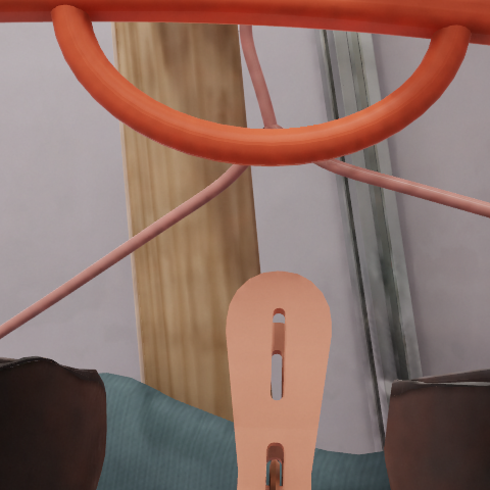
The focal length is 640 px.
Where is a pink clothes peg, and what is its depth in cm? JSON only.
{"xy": [266, 435], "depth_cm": 9.8}
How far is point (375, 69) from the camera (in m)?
0.439
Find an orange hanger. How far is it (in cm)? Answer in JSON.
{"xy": [153, 2], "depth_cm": 9.6}
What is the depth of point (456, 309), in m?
0.402
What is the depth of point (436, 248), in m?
0.415
